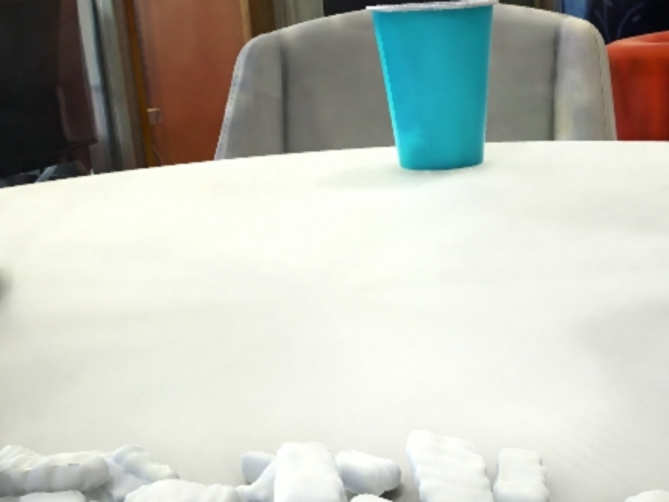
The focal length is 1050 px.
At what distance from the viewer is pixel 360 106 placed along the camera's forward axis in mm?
1518

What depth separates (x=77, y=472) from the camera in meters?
0.259

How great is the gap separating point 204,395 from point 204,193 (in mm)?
401

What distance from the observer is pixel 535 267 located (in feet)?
1.580

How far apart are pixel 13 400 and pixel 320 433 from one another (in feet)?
0.390

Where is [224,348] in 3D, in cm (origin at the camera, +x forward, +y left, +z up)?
(40.5, 4.2, -3.7)

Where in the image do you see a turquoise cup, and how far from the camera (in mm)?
[455, 51], 734 mm

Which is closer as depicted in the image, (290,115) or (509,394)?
(509,394)

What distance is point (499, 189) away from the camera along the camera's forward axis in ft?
2.220

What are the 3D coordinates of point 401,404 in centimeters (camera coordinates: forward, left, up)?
(33.3, -2.1, -4.9)

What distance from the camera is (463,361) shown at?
366mm

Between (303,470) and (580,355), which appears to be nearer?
(303,470)

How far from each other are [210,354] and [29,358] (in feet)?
0.234

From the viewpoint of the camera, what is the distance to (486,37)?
74.8 cm

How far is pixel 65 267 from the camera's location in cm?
56.1

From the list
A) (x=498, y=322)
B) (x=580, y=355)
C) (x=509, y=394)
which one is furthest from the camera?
(x=498, y=322)

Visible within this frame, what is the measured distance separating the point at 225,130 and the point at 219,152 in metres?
0.032

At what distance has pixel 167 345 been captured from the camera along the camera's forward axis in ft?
1.363
